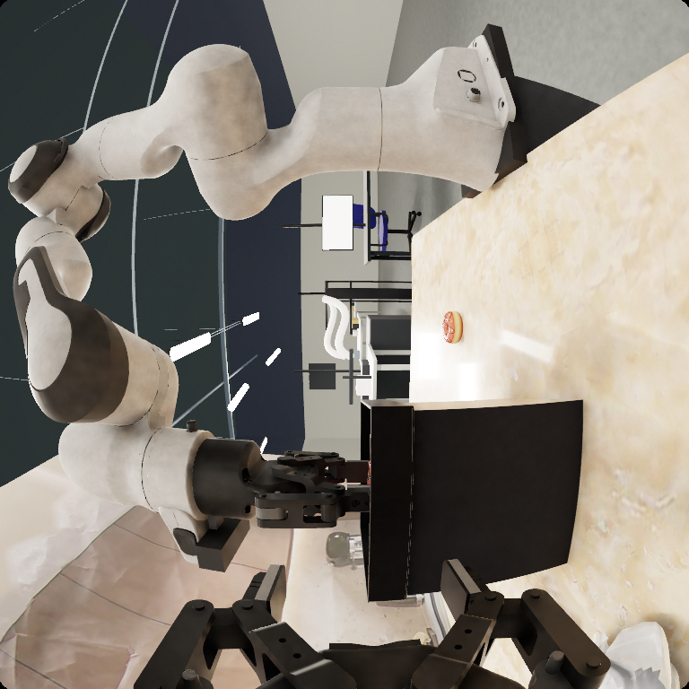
Input: Relative to my fingertips, how far to the side is the black box lid at x=388, y=460, in centimetres?
Output: Right: 1.8 centimetres.
Input: Relative to the hand, does the black box at x=503, y=513 fall on the left or right?
A. left
B. right
Output: B. right
Input: How much left-right adjustment before the fingers are lined up with the surface at x=521, y=164?
A. right: 17.9 centimetres
B. left: 17.9 centimetres
Output: A. right: 17.9 centimetres
Input: would 10 centimetres of forward travel leave the gripper short of the black box at x=503, y=513
A. No
B. Yes
Output: A. No
Input: how much further forward from the jaw tips to the black box lid at x=388, y=460
A. 26.5 centimetres
B. 9.6 centimetres
C. 5.8 centimetres
D. 15.9 centimetres
Output: C. 5.8 centimetres
Input: Estimate the distance between the fingertips and the surface at x=604, y=349.
A. 39.3 centimetres
B. 22.2 centimetres
C. 69.7 centimetres
D. 123.4 centimetres
Output: B. 22.2 centimetres
